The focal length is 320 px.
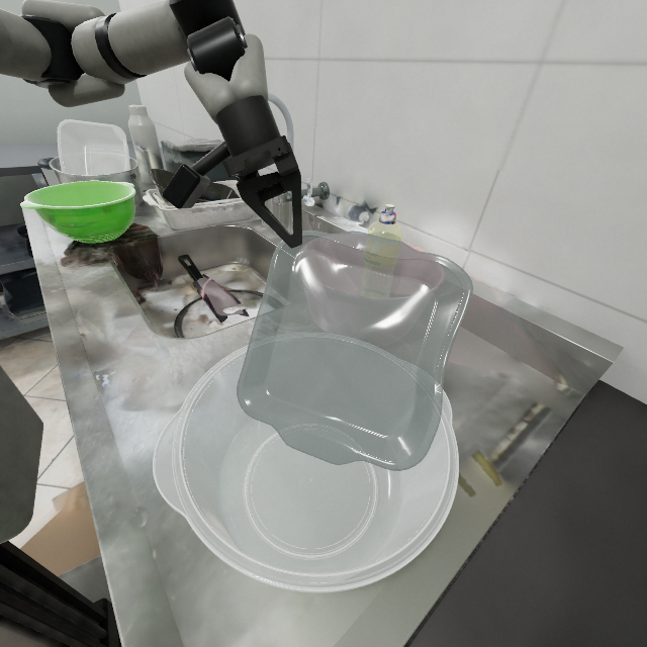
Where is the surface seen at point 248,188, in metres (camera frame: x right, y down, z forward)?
(-0.078, -0.140, 0.328)

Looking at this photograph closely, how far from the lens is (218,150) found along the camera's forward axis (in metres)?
0.329

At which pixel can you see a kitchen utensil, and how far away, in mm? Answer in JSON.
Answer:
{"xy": [210, 290], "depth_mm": 917}

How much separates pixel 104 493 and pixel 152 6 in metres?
0.554

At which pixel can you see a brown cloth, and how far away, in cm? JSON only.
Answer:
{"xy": [137, 262], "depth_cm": 93.0}

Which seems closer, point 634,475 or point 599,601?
point 599,601

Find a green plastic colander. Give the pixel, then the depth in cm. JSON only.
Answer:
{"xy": [107, 209], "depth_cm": 80.3}

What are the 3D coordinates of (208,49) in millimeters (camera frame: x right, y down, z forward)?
(-110, -264, 304)

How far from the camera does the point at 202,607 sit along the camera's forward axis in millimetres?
300

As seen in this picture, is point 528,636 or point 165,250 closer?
point 528,636

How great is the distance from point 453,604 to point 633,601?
189mm

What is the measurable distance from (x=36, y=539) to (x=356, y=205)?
154.7 centimetres

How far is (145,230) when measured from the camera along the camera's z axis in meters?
0.978

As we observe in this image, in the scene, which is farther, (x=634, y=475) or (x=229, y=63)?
(x=634, y=475)

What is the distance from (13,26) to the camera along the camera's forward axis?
0.378 meters

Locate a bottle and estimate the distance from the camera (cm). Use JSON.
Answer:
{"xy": [142, 146], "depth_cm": 125.1}

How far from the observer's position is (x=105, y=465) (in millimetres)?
396

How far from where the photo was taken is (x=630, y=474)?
434 millimetres

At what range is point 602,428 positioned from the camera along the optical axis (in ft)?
1.621

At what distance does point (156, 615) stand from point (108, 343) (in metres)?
0.438

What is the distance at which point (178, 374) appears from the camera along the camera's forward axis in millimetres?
529
